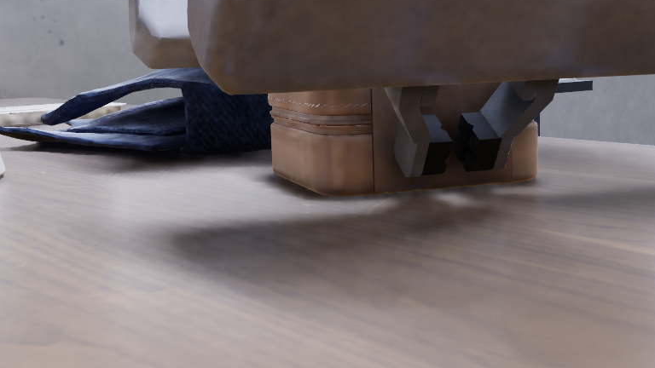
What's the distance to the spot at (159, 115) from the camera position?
23.2 inches
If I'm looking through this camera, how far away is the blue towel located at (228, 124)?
20.9 inches
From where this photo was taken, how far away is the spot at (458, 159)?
14.7 inches
